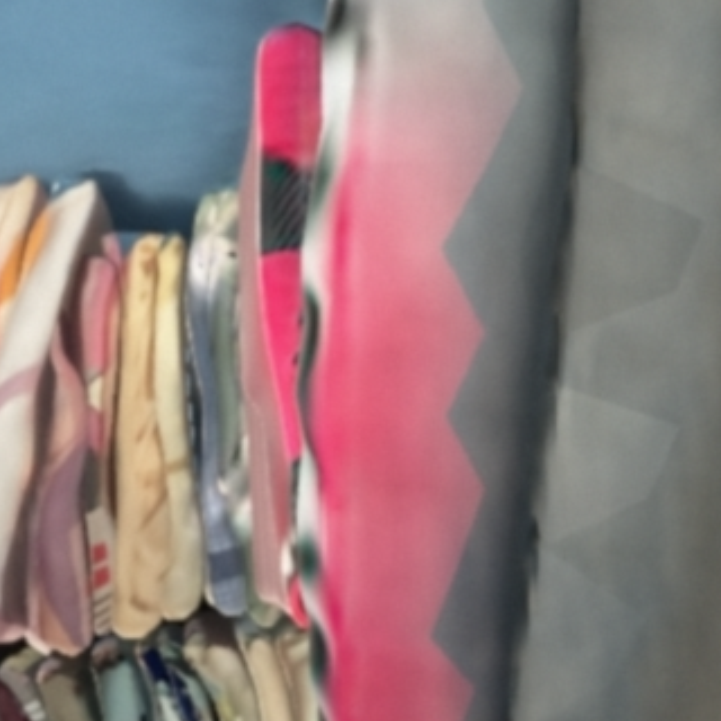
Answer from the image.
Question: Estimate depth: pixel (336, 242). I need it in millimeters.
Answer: Approximately 50 millimeters.

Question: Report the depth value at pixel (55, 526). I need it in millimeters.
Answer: It's about 519 millimeters away.

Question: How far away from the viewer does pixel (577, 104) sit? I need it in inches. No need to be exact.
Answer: Around 2 inches.

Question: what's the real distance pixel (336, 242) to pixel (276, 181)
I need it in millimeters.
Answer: Estimated: 270 millimeters.

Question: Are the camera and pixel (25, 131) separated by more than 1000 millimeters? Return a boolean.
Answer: False

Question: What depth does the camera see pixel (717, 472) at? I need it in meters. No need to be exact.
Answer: That's 0.05 meters.

